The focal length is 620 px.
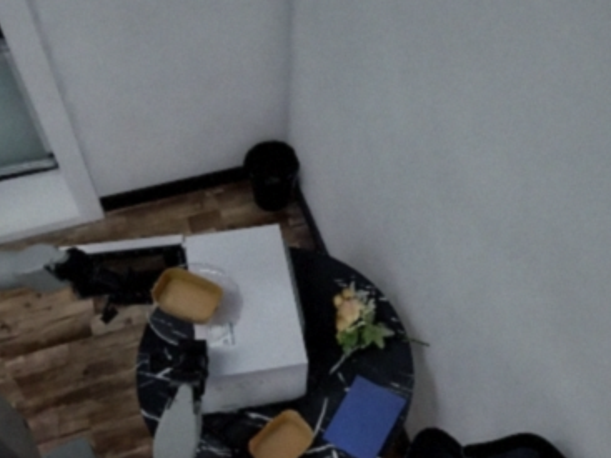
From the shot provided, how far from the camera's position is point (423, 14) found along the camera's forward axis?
1.440 m

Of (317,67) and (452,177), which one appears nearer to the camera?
(452,177)

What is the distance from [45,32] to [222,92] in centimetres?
74.3

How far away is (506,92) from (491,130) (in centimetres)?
9.9

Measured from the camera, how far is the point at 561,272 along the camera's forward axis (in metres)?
1.173

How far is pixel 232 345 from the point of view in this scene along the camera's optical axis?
60.09 inches

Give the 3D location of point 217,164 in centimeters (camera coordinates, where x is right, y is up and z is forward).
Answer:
(-42.8, 31.1, 295.0)

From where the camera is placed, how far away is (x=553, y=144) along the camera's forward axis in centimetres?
111.2

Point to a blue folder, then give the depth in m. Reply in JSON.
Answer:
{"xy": [352, 420], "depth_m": 1.685}

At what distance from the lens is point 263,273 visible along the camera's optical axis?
1.654 m

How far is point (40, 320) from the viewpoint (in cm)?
259.6

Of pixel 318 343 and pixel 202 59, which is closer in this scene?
pixel 318 343

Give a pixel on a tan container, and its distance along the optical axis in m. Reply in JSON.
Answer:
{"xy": [182, 287], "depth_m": 1.571}

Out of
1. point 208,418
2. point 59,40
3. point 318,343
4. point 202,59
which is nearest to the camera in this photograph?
point 208,418

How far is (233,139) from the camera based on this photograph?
2855 mm

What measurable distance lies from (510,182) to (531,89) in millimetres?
204

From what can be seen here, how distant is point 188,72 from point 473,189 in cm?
146.4

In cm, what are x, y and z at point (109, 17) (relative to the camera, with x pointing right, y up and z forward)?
(-69.9, 74.9, 217.3)

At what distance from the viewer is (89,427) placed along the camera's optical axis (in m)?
2.337

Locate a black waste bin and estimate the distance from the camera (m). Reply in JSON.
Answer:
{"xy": [277, 177], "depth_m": 3.060}
